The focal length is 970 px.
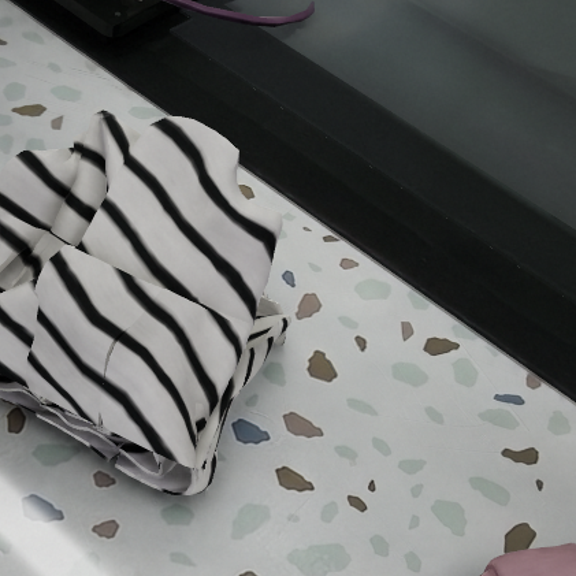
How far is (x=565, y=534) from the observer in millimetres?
460

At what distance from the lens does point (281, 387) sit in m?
0.489

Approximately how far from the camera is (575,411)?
0.510 m

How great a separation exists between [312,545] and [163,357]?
4.65 inches

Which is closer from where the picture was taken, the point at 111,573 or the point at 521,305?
the point at 111,573

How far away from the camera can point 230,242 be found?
40.0 centimetres

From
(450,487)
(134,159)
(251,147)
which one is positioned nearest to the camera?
(134,159)

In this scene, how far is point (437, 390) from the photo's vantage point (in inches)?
19.85

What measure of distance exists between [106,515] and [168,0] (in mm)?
347

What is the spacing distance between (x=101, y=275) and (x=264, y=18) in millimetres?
334

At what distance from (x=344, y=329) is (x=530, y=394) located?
0.104 m

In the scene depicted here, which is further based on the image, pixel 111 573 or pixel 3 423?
pixel 3 423

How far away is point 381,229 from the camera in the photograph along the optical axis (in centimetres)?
56.9

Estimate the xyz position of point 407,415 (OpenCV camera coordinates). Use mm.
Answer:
(60, 64, 491)

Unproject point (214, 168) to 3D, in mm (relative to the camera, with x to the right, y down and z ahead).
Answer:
(-30, -48, 395)

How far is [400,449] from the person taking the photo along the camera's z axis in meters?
0.477

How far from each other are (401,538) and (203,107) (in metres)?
0.305

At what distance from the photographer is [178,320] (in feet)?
1.291

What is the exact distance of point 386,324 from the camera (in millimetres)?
528

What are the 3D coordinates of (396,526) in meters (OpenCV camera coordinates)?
(0.050, 0.110, 0.449)

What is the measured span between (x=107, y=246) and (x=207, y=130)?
6.3 centimetres

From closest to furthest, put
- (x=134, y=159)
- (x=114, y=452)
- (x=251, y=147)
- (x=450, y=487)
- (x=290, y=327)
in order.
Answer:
(x=134, y=159) < (x=114, y=452) < (x=450, y=487) < (x=290, y=327) < (x=251, y=147)

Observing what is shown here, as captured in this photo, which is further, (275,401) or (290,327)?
(290,327)
